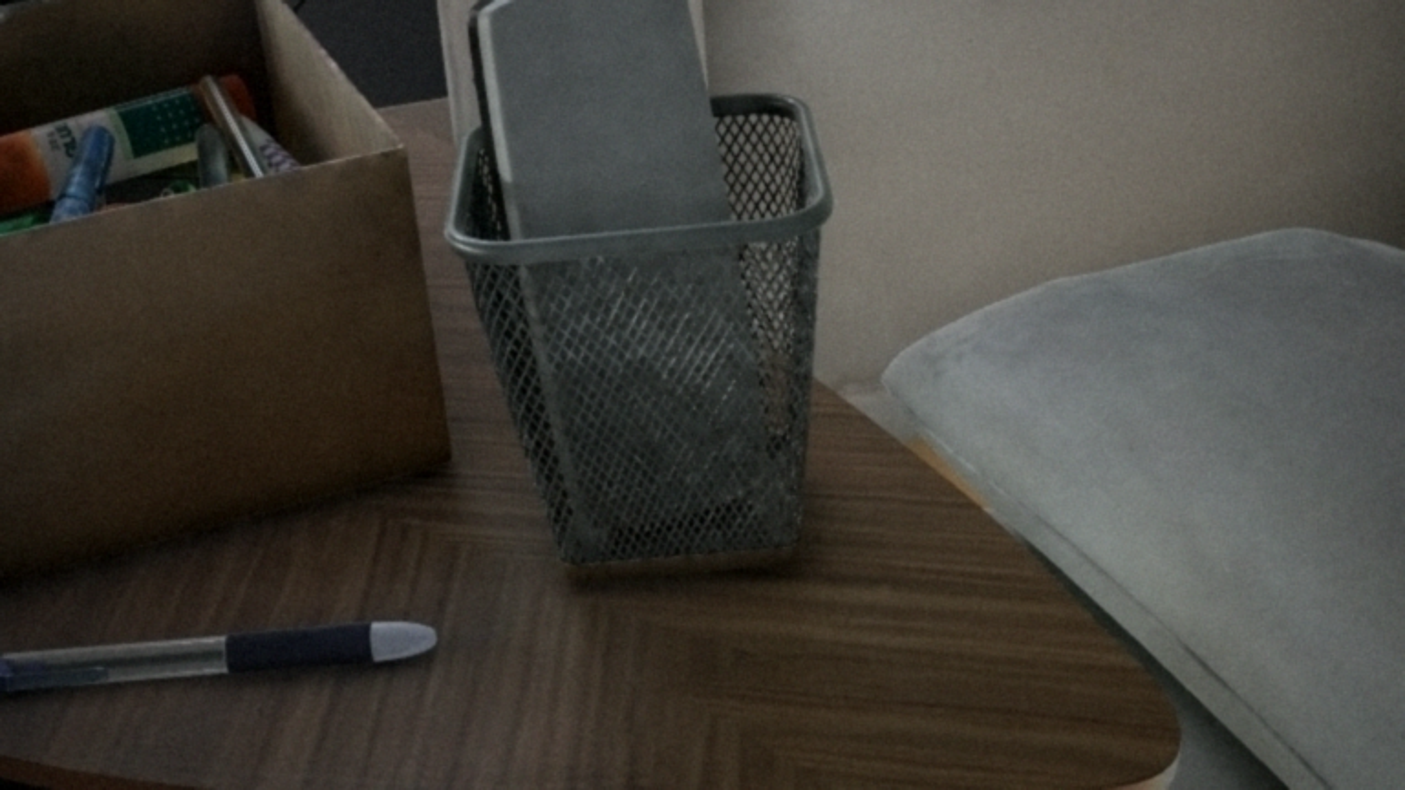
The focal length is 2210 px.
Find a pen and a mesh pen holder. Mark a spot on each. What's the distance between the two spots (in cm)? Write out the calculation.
Pen: at (17, 672), depth ≈ 58.7 cm
Mesh pen holder: at (736, 544), depth ≈ 61.1 cm
Gap across the image ≈ 19.4 cm
Depth gap = 61.1 − 58.7 = 2.4 cm
Distance = √(gap across the image² + depth gap²) = √(19.4² + 2.4²) = 19.5 cm
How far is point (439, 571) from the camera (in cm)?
63.1
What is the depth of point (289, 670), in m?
0.591
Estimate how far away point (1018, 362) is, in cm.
119.4
